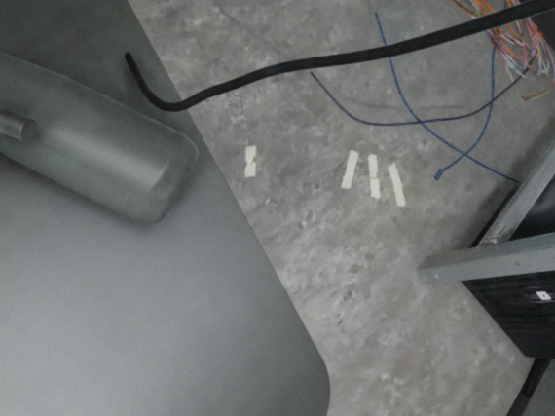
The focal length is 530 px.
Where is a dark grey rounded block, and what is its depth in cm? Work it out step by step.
Location: (136, 175)
Edge pixels: (48, 177), (92, 89)
Apparent span = sqrt((92 - 48)^2 + (177 - 89)^2) = 98 px
Physical span: about 4.8 cm
Distance = focal length * physical span / apparent span = 530 * 4.8 / 98 = 26.0 cm
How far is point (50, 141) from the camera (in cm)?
25.3
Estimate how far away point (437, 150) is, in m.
1.497
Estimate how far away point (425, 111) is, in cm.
152.1
